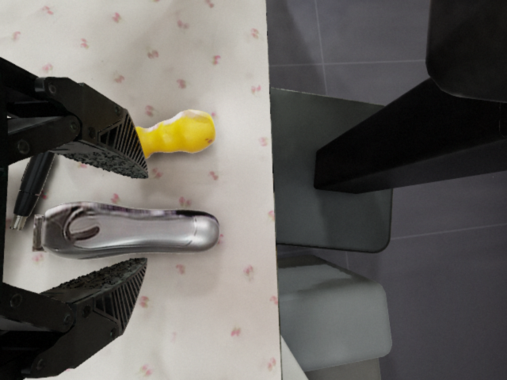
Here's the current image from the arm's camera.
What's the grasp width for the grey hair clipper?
Looks like 3.5 cm.
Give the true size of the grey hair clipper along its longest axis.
It comes to about 13.4 cm.
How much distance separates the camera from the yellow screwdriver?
22.6 cm or so.
